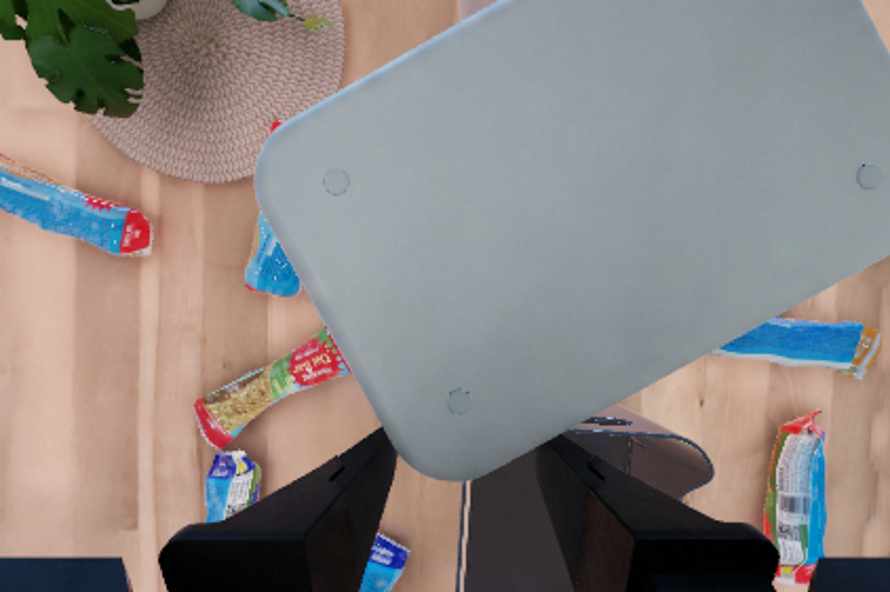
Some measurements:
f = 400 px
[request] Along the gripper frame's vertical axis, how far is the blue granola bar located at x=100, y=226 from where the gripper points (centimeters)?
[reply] Up: 5 centimeters
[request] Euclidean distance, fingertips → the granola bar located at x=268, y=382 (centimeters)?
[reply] 18 centimeters
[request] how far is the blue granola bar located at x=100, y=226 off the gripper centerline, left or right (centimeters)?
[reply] Left: 25 centimeters
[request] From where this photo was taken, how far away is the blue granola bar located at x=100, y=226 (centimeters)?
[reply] 27 centimeters
